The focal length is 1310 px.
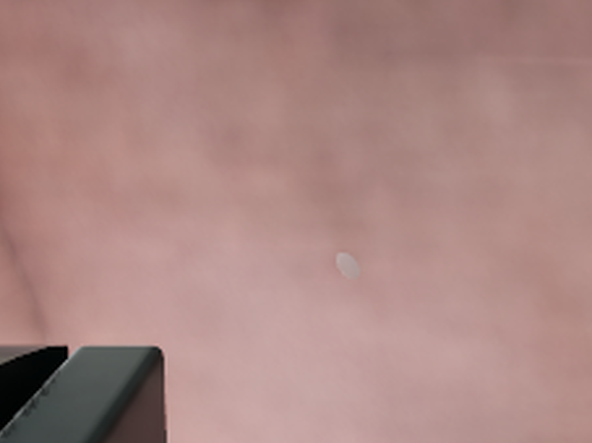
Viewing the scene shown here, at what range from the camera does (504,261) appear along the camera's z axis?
0.808 feet

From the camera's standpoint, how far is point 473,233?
248 mm

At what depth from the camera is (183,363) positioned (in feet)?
1.152

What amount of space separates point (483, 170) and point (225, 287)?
0.323 ft

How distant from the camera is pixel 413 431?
0.294 m

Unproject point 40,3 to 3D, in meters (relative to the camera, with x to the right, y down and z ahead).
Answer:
(-0.059, -0.051, 0.313)

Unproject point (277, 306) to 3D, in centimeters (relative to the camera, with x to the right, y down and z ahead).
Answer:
(-0.4, 2.0, 30.7)

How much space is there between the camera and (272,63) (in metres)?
0.265

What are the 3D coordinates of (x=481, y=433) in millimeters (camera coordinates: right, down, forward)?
(39, 45, 277)

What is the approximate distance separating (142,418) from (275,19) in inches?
6.53

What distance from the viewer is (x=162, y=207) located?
1.049ft

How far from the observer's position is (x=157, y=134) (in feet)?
1.003

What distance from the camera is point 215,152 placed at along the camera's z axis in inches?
11.56

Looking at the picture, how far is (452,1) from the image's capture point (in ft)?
0.734

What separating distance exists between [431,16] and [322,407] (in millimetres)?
119
